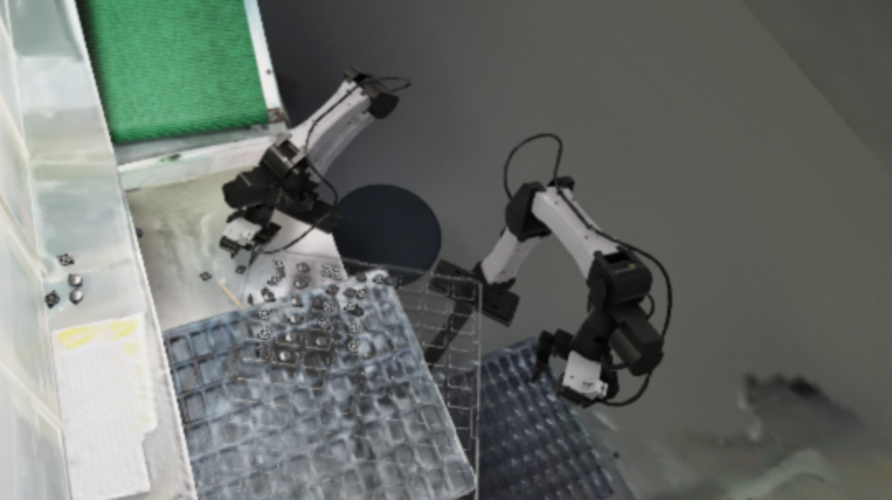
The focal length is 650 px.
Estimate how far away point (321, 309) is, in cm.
113.7
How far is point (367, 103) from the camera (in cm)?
135.5
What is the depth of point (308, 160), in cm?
129.8
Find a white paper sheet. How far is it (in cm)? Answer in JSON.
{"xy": [114, 406], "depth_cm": 88.2}
